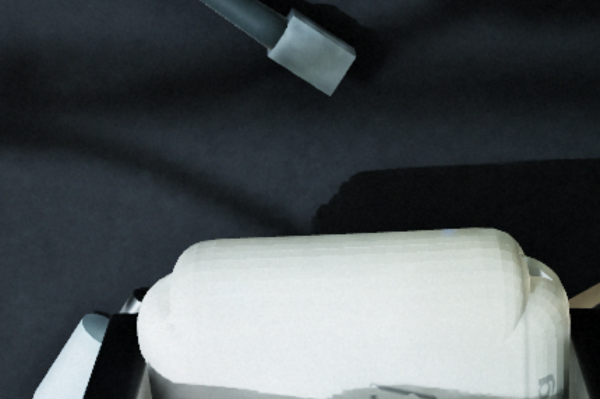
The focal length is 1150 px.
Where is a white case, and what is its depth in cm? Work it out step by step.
Pixel: (424, 356)
Endpoints: (152, 394), (569, 376)
Size in the image = sqrt((569 - 152)**2 + (394 - 376)**2) = 417 px
True size ~ 5.6 cm
Distance = focal length * true size / size in the image = 1150 * 5.6 / 417 = 15.4 cm
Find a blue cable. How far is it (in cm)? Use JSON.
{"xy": [261, 23], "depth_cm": 16.9}
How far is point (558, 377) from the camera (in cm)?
15.5
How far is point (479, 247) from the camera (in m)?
0.151
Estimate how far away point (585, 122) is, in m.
0.190
